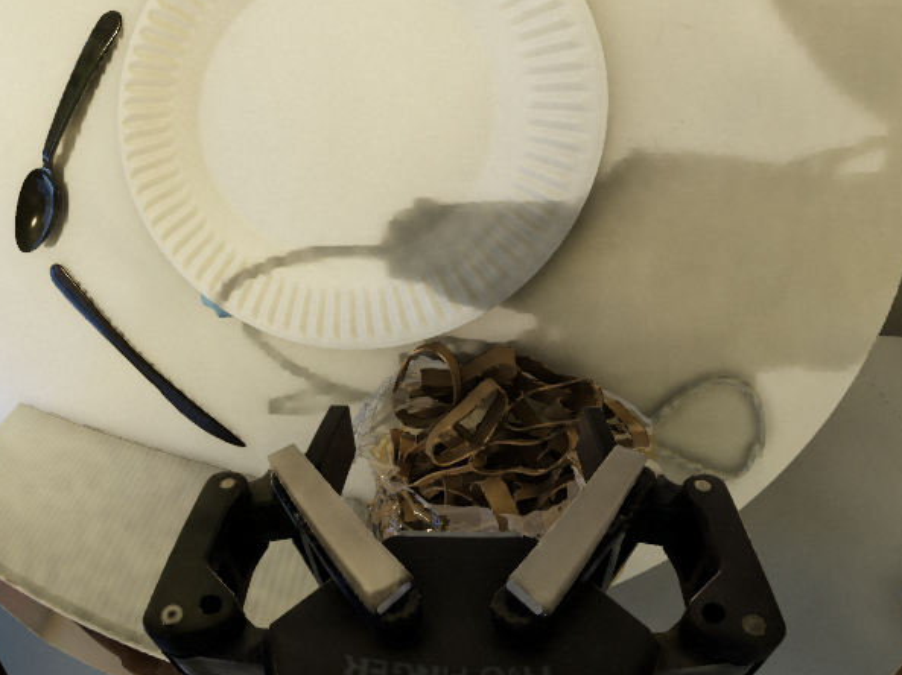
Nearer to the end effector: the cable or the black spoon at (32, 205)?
That's the cable.

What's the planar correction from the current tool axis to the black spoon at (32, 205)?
It's 0.269 metres left and 0.104 metres up in the gripper's frame.

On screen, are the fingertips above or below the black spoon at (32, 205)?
In the camera image, the fingertips are below the black spoon at (32, 205).

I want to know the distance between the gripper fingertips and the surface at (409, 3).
The gap is 0.169 metres.

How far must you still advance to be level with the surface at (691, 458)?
0.093 metres in the pointing direction.

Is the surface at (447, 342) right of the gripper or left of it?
Easy: left.

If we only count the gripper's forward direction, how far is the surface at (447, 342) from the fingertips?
I'd say 0.075 metres.

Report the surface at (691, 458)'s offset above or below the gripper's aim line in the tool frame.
The up/down move of the end effector in its own frame that lines it up with the surface at (691, 458) is 0.102 metres down.

